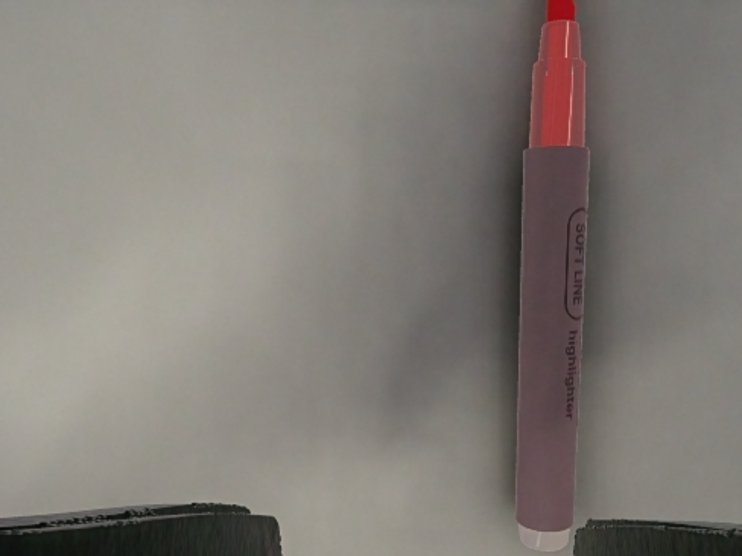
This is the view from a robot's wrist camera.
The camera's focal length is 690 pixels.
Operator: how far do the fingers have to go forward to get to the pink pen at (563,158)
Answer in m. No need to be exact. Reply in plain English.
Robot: Roughly 0.05 m ahead of the tips.
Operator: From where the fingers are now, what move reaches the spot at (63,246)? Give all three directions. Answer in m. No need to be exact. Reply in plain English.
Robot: Roughly 0.07 m to the left, 0.01 m up and 0.05 m forward.
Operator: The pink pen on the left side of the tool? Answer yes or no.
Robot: No.
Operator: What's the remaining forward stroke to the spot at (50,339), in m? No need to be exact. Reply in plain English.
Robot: About 0.05 m.
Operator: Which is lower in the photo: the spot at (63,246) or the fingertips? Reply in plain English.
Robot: In the photo, the fingertips appear lower than the spot at (63,246).
